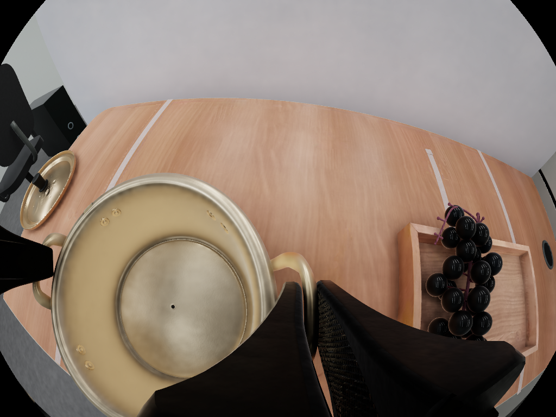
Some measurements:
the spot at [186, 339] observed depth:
131 millimetres
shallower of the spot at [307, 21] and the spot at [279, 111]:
the spot at [307, 21]
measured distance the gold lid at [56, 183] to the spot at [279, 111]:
396 millimetres
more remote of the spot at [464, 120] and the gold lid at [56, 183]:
the spot at [464, 120]
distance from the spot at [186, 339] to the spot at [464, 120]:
492 millimetres
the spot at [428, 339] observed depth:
29 millimetres
